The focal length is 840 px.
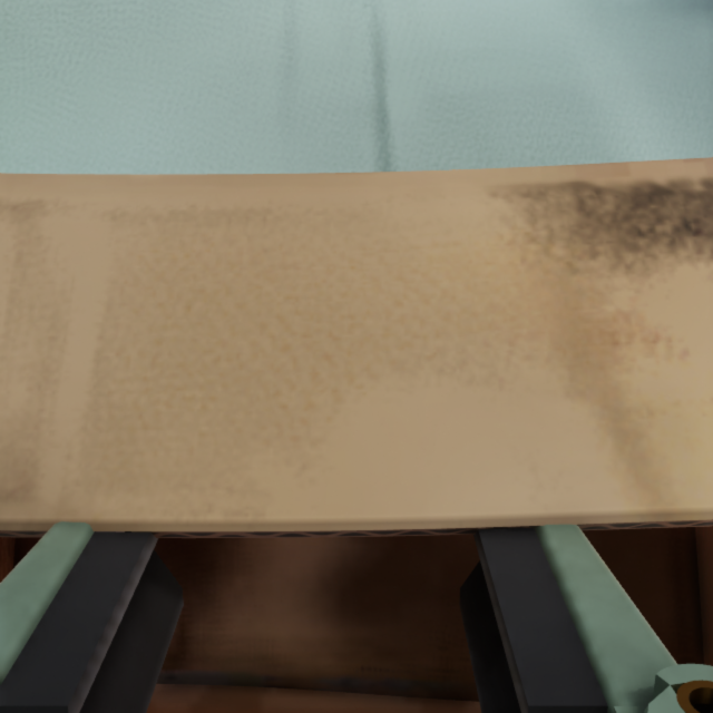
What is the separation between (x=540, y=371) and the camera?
121mm

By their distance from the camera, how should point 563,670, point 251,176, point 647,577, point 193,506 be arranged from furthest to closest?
point 647,577
point 251,176
point 193,506
point 563,670

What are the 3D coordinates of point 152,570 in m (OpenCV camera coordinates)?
(-0.031, 0.032, 0.126)

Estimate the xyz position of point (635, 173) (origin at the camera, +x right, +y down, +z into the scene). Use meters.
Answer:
(0.044, -0.029, 0.134)

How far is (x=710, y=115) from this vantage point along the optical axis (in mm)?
286

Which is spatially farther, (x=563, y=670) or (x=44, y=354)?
(x=44, y=354)

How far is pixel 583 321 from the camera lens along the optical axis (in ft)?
0.406

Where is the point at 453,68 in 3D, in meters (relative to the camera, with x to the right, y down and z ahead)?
(0.033, -0.099, 0.289)

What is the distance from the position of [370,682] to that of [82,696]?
18.5cm

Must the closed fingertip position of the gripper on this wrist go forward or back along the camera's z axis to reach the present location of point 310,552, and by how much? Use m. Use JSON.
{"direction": "forward", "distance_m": 0.129}

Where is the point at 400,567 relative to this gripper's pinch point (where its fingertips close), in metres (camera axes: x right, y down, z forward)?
(0.019, 0.036, 0.128)

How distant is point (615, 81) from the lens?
28.8 cm

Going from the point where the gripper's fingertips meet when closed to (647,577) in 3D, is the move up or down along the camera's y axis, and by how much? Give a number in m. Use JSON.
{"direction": "down", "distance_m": 0.039}

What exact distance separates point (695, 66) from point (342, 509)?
244 mm

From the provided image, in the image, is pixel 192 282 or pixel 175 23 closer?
pixel 192 282

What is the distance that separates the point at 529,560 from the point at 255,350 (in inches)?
1.89

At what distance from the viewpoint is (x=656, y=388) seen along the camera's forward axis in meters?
0.119

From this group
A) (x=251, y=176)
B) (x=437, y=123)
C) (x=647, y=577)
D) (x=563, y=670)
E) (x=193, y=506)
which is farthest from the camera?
(x=437, y=123)

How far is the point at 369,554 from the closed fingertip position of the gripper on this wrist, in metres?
0.133

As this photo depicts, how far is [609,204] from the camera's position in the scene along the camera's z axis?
0.432 ft

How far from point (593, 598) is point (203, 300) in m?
0.068

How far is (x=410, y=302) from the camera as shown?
0.411 feet

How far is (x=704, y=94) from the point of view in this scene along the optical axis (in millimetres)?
287

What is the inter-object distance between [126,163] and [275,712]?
0.180 m

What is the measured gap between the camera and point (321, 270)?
12.8 cm

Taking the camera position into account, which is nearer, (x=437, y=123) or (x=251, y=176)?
(x=251, y=176)

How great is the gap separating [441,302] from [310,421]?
0.027 metres
